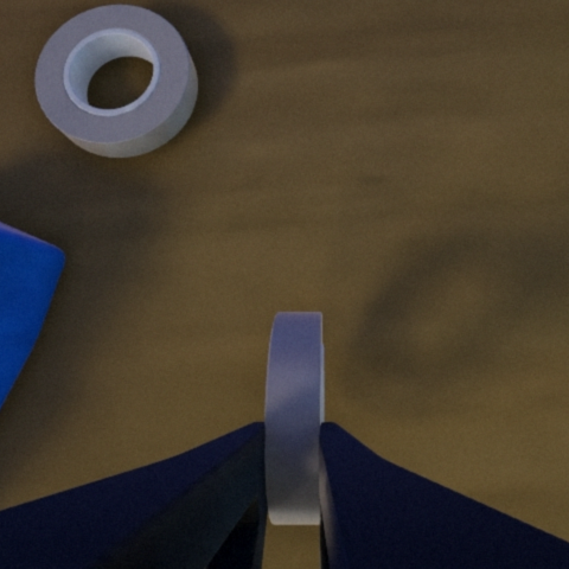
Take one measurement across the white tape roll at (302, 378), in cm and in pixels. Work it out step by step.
True size ≈ 4.1 cm
Opposite edges: (293, 312), (293, 525)
Size in pixels = 525 - 312 = 213 px
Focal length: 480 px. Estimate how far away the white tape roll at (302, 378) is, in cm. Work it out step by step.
Distance from the camera = focal length · true size / size in pixels = 480 · 4.1 / 213 = 9.2 cm
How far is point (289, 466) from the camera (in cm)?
8.6
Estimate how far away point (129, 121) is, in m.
0.148
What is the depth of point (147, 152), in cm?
15.6
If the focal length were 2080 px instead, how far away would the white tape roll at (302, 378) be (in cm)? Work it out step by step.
Distance from the camera = focal length · true size / size in pixels = 2080 · 4.1 / 213 = 40.0 cm
